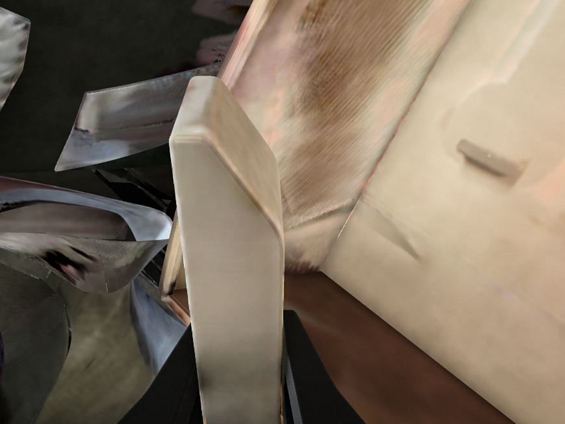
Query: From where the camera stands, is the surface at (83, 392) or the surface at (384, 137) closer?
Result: the surface at (384, 137)
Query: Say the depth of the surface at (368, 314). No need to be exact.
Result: 11 inches
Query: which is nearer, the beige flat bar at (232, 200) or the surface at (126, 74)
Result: the beige flat bar at (232, 200)
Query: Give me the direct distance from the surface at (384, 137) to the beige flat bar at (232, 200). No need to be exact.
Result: 8 inches
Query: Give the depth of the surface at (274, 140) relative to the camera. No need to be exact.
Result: 9 inches
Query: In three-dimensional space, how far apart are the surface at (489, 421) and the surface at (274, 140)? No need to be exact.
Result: 7 inches
